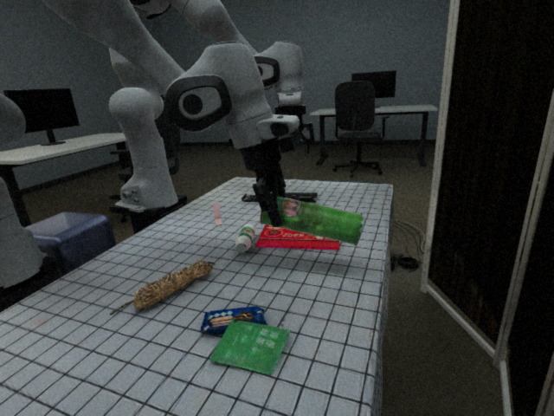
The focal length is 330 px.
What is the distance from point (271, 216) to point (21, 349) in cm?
47.3

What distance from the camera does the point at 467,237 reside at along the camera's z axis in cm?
142.5

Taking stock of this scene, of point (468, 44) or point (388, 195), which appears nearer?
point (388, 195)

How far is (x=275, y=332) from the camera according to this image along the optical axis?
521 mm

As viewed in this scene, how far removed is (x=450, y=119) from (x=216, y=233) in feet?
3.845

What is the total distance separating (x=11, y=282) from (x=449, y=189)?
1.602m

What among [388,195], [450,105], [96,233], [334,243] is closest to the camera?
[334,243]

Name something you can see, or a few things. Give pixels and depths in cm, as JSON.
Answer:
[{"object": "green chips can", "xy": [339, 227], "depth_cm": 64.5}, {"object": "green flat packet", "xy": [266, 353], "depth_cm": 48.9}, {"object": "blue snack packet", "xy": [220, 324], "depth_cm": 54.0}]

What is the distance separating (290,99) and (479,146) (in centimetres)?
84.2

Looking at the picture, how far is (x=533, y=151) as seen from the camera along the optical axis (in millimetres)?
1064

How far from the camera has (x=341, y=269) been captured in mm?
715

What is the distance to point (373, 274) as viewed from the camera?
0.688 meters

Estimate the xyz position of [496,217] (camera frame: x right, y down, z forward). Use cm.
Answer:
(82.9, 3.8, 125.2)

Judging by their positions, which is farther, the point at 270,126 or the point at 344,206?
the point at 344,206

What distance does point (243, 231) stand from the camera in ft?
2.759

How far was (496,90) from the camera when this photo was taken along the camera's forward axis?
1.190m

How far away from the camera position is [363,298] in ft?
2.013

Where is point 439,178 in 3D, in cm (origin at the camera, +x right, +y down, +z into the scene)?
(77.4, -14.2, 157.9)
